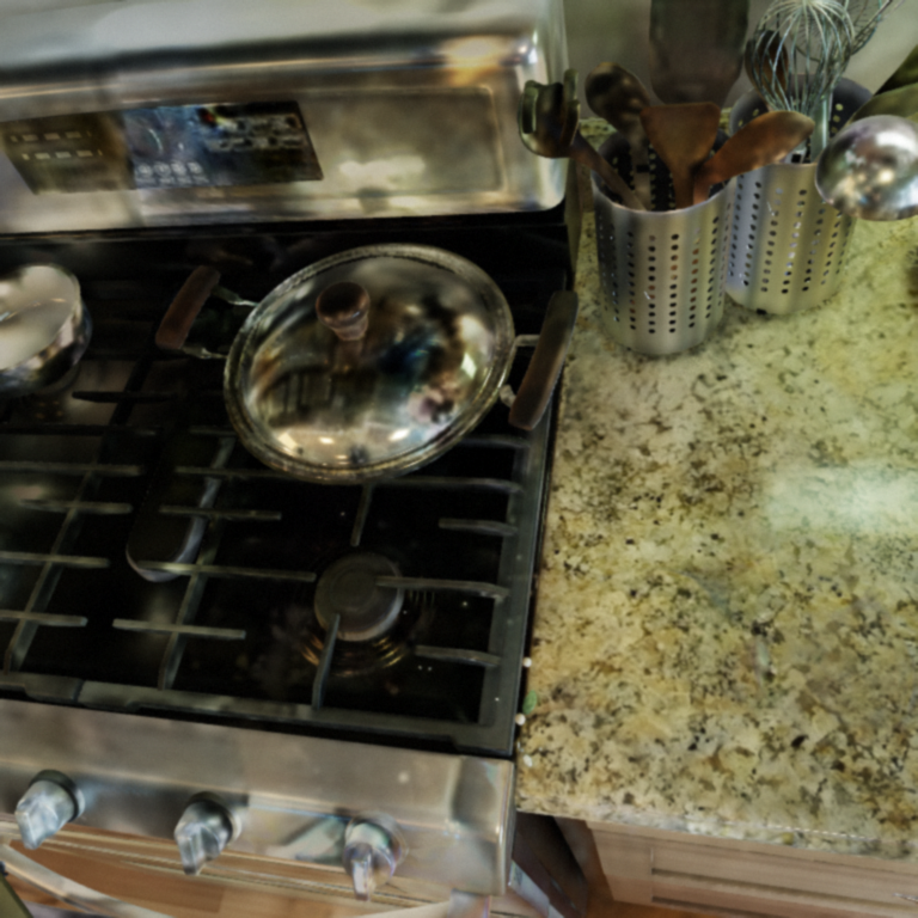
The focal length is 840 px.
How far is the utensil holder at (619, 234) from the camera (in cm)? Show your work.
Actual size ≈ 11.6 cm
Edge pixels: (596, 246), (730, 246)
Size in pixels = 730 − 596 = 134 px
Depth = focal length × actual size / size in pixels = 840 × 11.6 / 134 = 72.7 cm
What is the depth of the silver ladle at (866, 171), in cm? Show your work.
Actual size ≈ 7.4 cm
Edge pixels: (866, 117), (866, 219)
Size in pixels = 219 − 117 = 102 px
Depth = focal length × actual size / size in pixels = 840 × 7.4 / 102 = 60.9 cm
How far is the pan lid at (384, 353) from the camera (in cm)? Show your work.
Actual size ≈ 26.9 cm
Edge pixels: (235, 428), (500, 295)
Size in pixels = √((500 − 235)² + (428 − 295)²) = 297 px
Depth = focal length × actual size / size in pixels = 840 × 26.9 / 297 = 76.1 cm
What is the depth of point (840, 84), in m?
0.724
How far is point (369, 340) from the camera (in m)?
0.730
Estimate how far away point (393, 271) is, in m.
0.780
